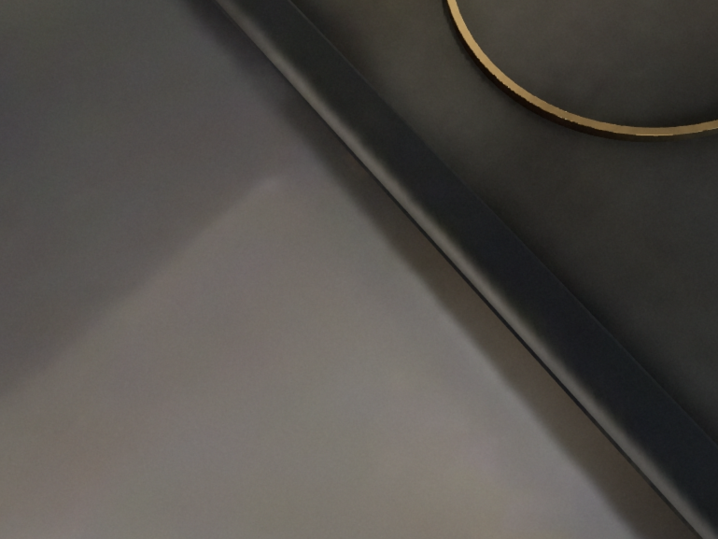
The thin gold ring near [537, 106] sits 0.121 m from the camera.
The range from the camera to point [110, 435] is 0.092 m.
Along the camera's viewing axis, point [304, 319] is 0.091 m out.
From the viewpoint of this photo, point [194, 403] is 0.091 m away.
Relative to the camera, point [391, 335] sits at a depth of 0.088 m.
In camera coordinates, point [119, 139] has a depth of 0.105 m.
